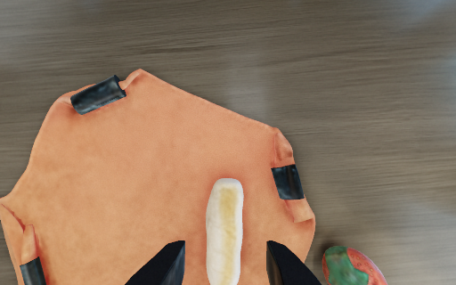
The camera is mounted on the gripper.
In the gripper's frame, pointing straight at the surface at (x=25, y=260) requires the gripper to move down.
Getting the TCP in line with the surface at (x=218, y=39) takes 9 millimetres left and 193 millimetres up.
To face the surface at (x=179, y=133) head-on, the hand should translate 49 millimetres left and 88 millimetres up.
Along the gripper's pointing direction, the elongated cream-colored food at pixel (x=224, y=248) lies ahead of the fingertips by 22 millimetres.
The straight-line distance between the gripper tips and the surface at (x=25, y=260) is 196 millimetres.
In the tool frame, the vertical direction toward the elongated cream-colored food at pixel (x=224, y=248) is down.
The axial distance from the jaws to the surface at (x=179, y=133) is 45 millimetres.
